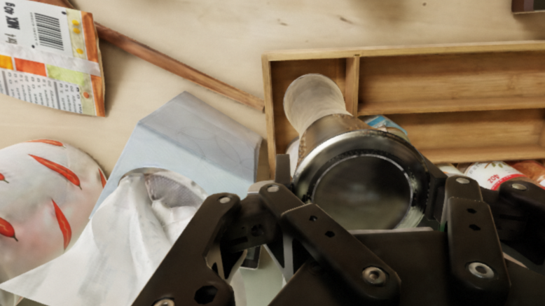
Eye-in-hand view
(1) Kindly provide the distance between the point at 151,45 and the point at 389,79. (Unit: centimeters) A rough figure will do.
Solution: Roughly 28 centimeters.
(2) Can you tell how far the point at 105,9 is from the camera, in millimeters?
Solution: Roughly 332 millimeters.
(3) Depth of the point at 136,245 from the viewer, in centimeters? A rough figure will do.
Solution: Roughly 22 centimeters.
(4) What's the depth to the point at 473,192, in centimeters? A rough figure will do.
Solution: Roughly 10 centimeters.
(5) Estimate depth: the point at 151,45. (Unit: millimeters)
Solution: Roughly 345 millimeters.
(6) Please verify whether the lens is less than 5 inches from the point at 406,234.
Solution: Yep.
